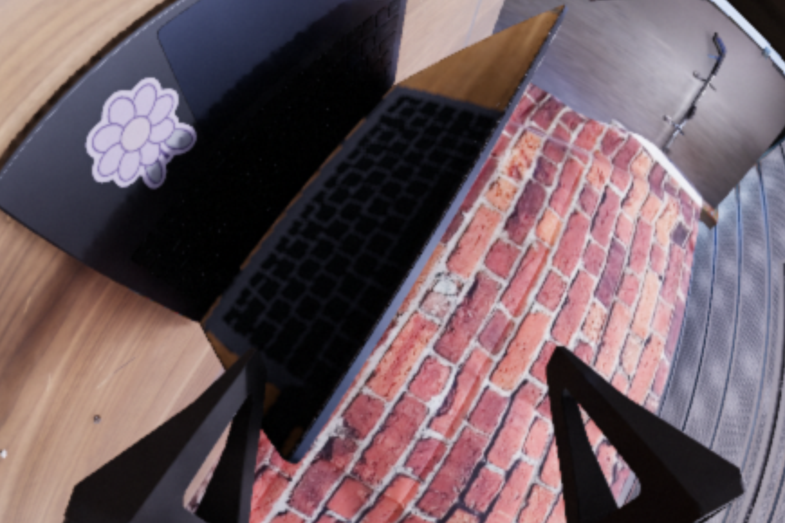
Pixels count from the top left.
The spot at pixel x=401, y=71 is located 14.3 inches from the end effector's fingertips.
The approach-axis offset between the TCP and the spot at pixel x=150, y=394 is 2.3 inches.
To reach the spot at pixel x=150, y=394, the hand has to go left.
The along-axis distance from the fingertips to the spot at pixel x=175, y=394 works out to 3.3 inches.
The left/right gap between the gripper fingers and the spot at pixel x=175, y=394 measures 8.3 inches to the left.
